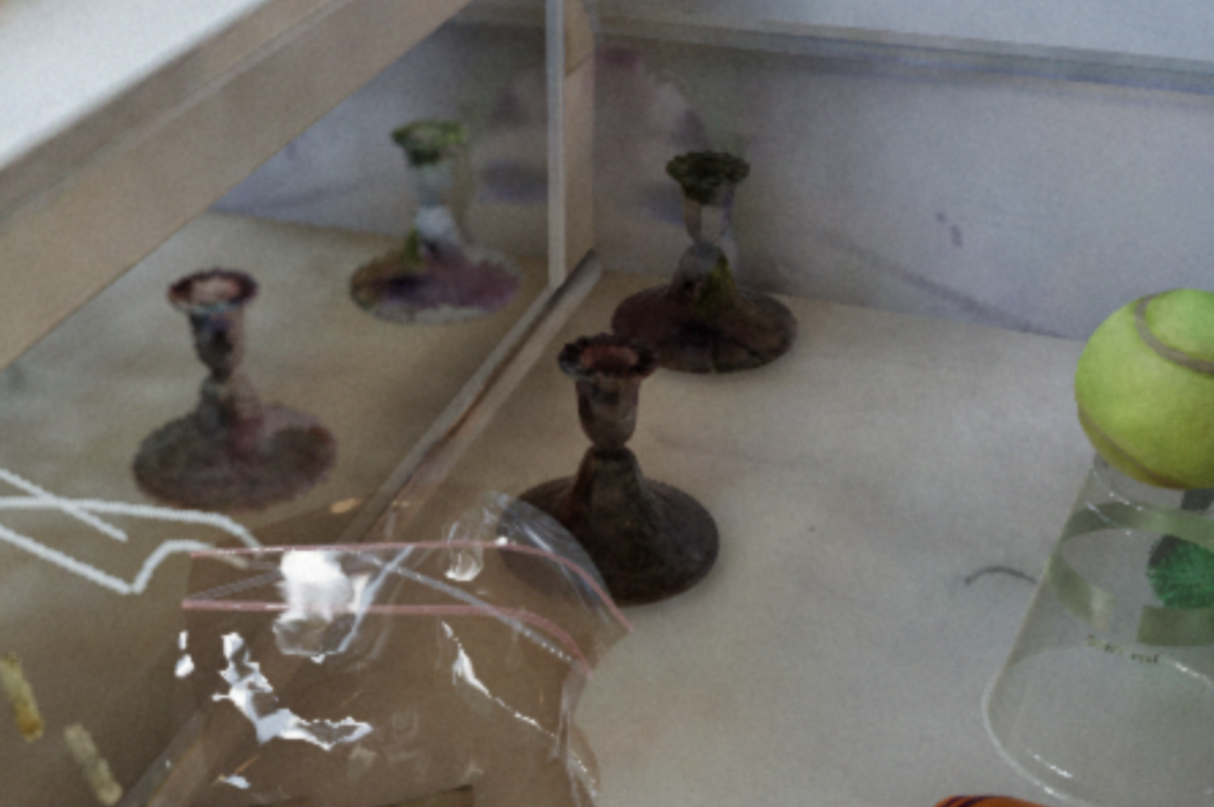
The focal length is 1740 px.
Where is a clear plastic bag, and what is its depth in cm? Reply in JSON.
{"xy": [356, 625], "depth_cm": 54.2}
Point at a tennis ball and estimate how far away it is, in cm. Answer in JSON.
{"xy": [1138, 369], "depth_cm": 53.6}
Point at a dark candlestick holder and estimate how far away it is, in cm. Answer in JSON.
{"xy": [642, 554], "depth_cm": 71.3}
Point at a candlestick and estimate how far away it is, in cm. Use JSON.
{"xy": [718, 314], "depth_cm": 87.2}
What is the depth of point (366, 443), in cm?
72.4
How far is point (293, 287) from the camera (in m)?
0.638
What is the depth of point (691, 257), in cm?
87.2
